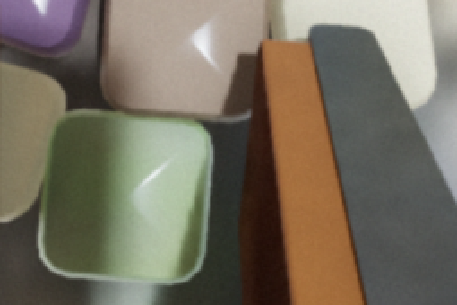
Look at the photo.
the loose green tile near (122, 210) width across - 0.011 m
